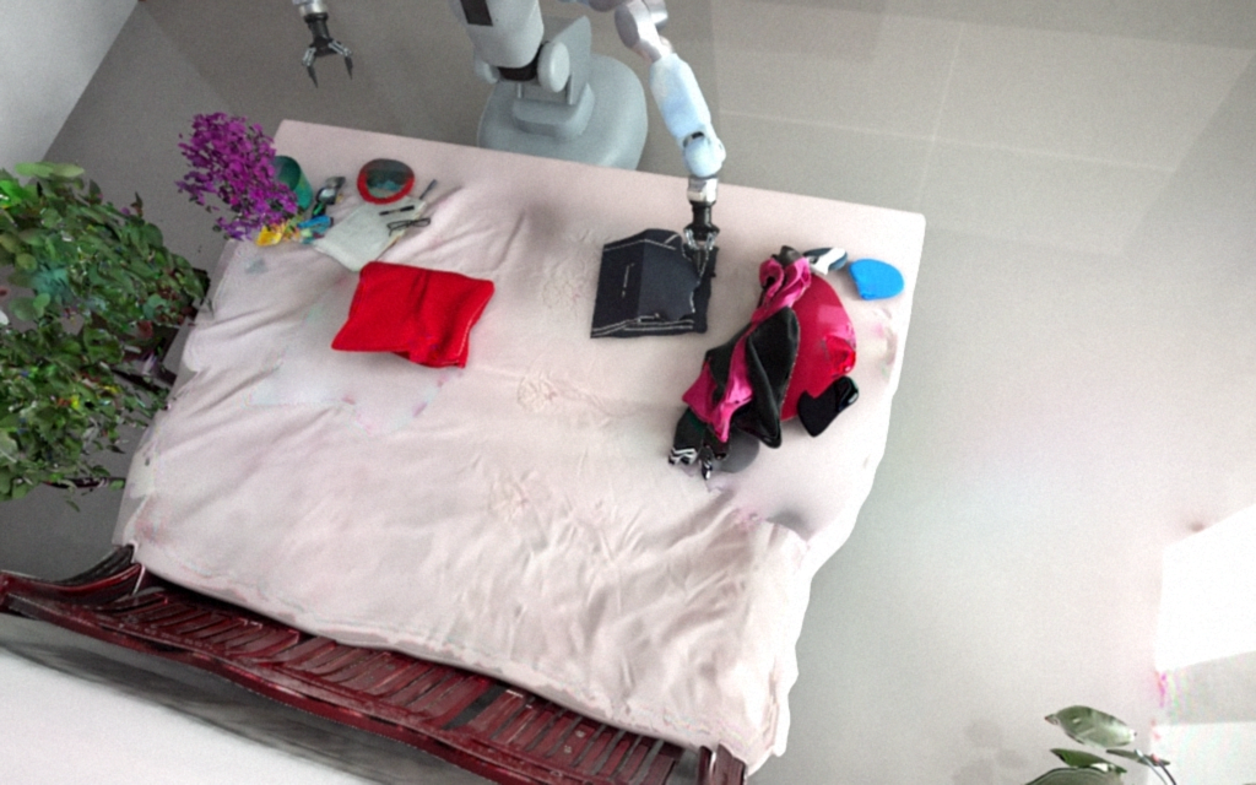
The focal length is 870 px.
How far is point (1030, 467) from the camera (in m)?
2.561
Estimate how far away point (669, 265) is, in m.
2.322
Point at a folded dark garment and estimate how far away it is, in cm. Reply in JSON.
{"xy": [671, 285], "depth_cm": 230.4}
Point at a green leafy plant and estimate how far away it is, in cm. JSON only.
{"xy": [52, 367], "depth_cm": 216.5}
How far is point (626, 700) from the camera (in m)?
2.004
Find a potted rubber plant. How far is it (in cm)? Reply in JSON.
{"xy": [1088, 723], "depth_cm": 183.6}
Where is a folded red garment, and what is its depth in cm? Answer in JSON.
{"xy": [420, 304], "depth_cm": 240.5}
